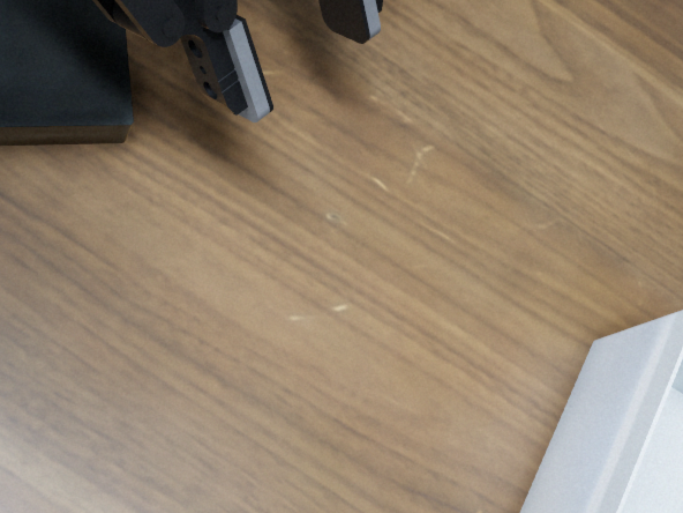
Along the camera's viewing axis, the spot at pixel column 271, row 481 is 18.1 inches out.
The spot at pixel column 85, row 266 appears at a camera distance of 18.1 inches.
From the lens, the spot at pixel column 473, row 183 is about 20.2 inches away.
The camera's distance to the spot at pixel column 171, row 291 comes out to 18.3 inches.
